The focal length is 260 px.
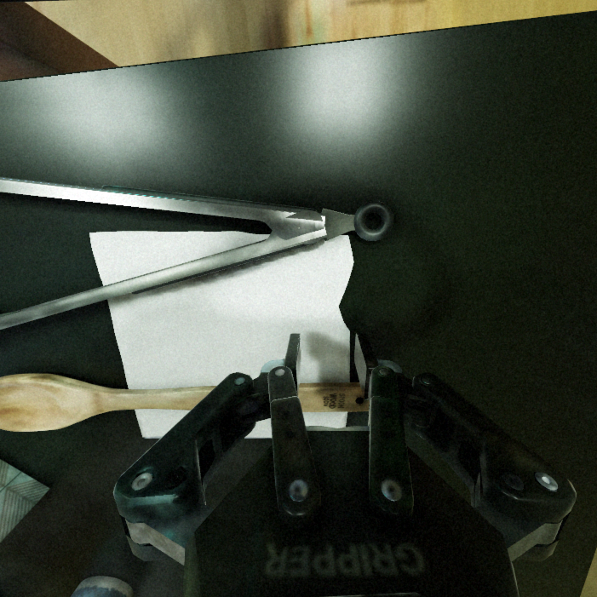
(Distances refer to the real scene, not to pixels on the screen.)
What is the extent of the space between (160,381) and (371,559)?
0.610ft

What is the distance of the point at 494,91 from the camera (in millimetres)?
123

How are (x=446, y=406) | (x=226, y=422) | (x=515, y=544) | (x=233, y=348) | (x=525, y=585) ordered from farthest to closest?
(x=525, y=585), (x=233, y=348), (x=226, y=422), (x=446, y=406), (x=515, y=544)

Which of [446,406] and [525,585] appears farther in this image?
[525,585]

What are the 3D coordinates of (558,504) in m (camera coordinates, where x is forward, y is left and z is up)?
(0.072, -0.074, -0.056)

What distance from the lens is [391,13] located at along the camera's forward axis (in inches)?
24.41

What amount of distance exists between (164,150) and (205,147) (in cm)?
2.4

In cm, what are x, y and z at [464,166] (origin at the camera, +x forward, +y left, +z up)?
(13.8, -10.0, 8.1)

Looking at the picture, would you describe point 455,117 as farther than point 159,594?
No

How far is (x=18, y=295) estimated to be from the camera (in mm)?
192

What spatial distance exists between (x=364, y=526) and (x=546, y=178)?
19.8 centimetres

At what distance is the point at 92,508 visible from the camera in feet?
0.889

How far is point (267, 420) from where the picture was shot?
0.217m

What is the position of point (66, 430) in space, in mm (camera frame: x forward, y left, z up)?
(237, 186, -103)

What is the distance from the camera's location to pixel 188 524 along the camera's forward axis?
8.3 cm

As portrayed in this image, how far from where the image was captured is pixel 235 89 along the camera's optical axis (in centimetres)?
13.4

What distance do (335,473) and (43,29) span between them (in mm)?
394

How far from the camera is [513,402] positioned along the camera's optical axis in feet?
0.648

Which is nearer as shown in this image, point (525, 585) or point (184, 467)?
point (184, 467)

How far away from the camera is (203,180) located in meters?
0.153

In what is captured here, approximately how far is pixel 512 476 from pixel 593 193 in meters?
0.176

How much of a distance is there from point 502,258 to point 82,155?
267 mm

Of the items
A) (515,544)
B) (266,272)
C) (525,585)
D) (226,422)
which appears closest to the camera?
(515,544)
